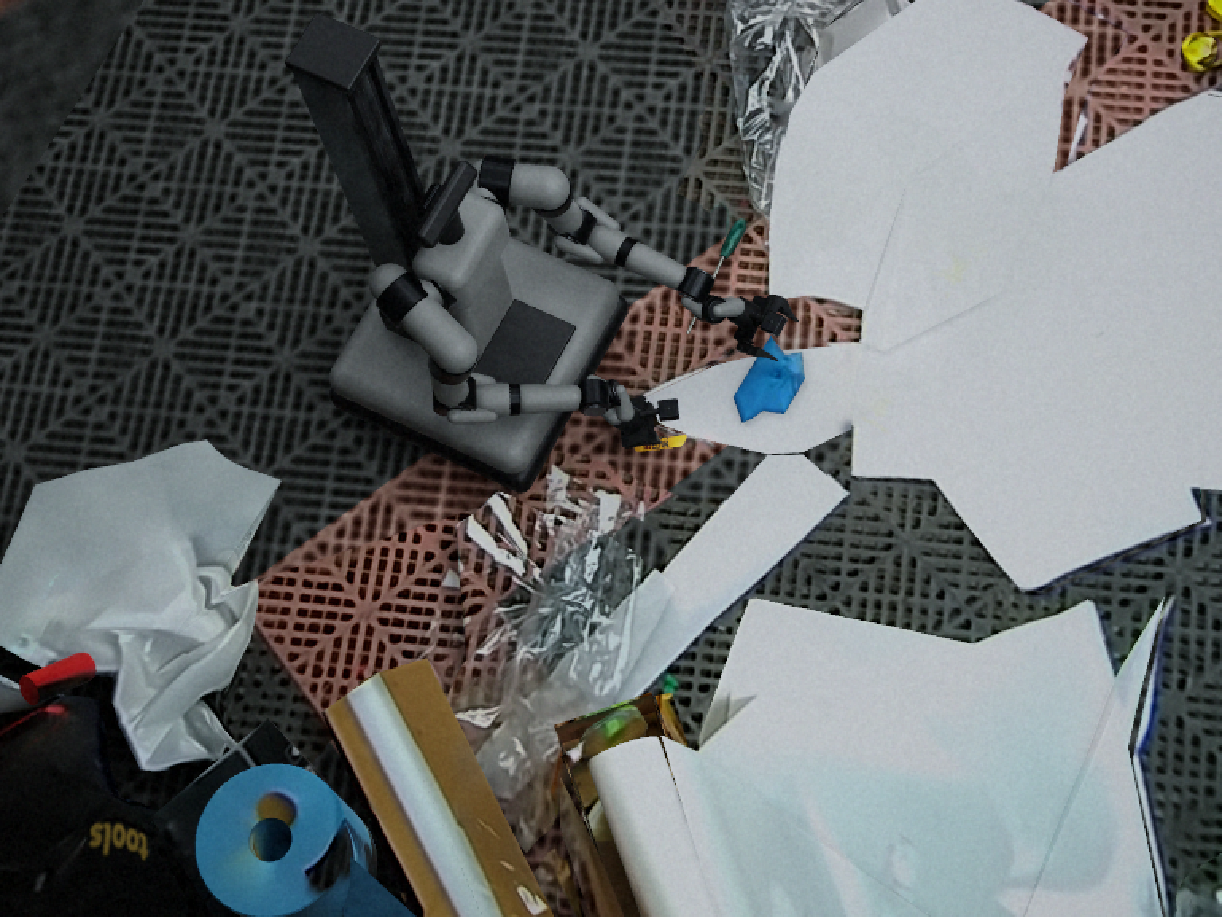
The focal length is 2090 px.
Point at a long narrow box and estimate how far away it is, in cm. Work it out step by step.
Pixel: (454, 841)
Edge pixels: (377, 837), (488, 783)
Size in the image = √((488 − 377)² + (837 − 783)²) = 123 px
True size ≈ 24.1 cm
Depth = focal length × true size ÷ size in the image = 2090 × 24.1 ÷ 123 = 409.5 cm
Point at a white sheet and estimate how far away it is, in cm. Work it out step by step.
Pixel: (979, 104)
Edge pixels: (794, 107), (1035, 213)
Size in the image = √((1035 − 794)² + (213 − 107)²) = 263 px
True size ≈ 58.9 cm
Depth = focal length × true size ÷ size in the image = 2090 × 58.9 ÷ 263 = 468.1 cm
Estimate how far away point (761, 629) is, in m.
4.275
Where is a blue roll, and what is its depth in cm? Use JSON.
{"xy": [242, 857], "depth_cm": 376.2}
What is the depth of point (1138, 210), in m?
4.569
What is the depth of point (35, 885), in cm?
411.5
